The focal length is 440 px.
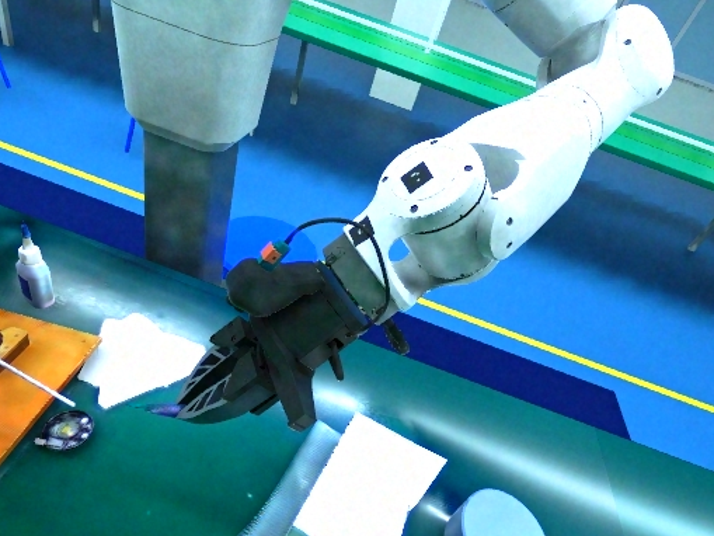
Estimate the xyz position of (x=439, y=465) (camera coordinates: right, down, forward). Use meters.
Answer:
(0.084, 0.200, 0.442)

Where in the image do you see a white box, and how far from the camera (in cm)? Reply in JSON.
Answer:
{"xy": [362, 500], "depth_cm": 39.1}

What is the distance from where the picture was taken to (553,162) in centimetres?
33.1

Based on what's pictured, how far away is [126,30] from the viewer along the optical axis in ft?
1.56

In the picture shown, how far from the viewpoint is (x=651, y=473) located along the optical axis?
600 mm

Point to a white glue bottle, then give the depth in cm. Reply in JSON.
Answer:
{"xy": [39, 282], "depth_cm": 50.5}

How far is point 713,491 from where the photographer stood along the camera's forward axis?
0.61m

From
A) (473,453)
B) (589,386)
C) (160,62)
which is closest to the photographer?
(160,62)

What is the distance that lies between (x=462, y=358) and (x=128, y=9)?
159.2 centimetres

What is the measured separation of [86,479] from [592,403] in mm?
1858

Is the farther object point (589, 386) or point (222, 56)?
point (589, 386)

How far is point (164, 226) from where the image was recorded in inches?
25.51

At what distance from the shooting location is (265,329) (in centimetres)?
31.6

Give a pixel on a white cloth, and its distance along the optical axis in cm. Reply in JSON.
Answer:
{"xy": [117, 361], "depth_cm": 50.1}

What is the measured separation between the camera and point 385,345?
5.548 feet

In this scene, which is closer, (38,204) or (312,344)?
(312,344)

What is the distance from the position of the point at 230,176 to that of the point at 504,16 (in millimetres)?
420

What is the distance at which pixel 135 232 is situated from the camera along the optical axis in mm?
1792

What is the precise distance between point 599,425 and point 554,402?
0.596 ft

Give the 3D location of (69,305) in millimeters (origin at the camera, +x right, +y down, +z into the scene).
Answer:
(-360, 47, 545)
